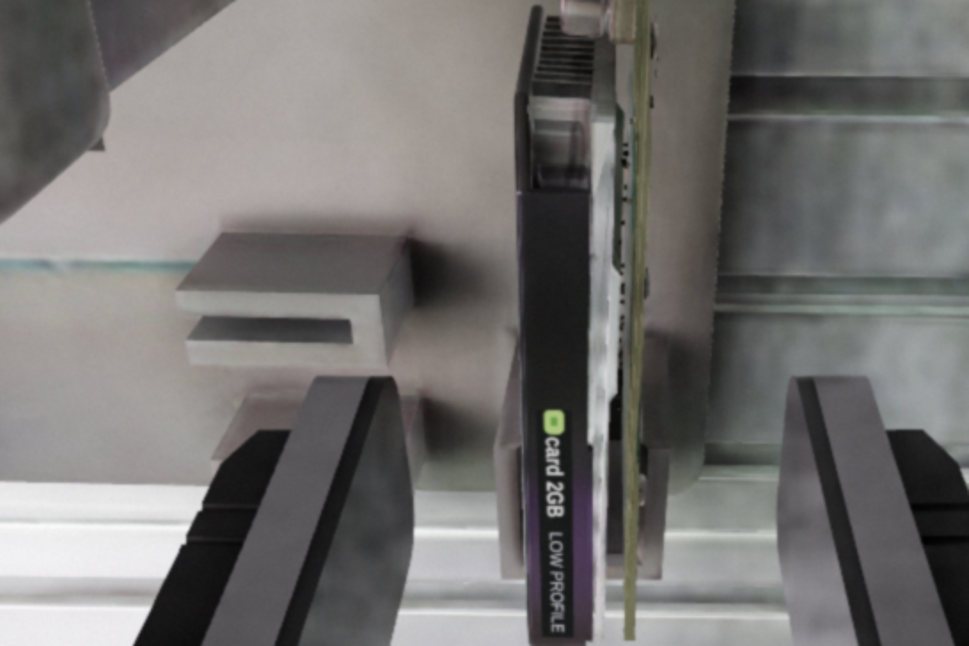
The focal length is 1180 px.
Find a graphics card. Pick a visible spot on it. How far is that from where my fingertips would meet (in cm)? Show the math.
Where the fingertips would meet: pixel (592, 487), depth ≈ 11.2 cm
Graphics card: pixel (574, 488), depth ≈ 16.3 cm
Ahead = object depth - fingertip depth = 16.3 - 11.2 = 5.1 cm
Right of the fingertips ≈ -0.4 cm
Down from the fingertips ≈ 0.4 cm
Distance = √(ahead² + right² + down²) = √(5.1² + (-0.4)² + 0.4²) = 5.1 cm
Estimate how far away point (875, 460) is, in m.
0.098
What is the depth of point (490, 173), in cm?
21.8
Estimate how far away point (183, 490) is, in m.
0.266
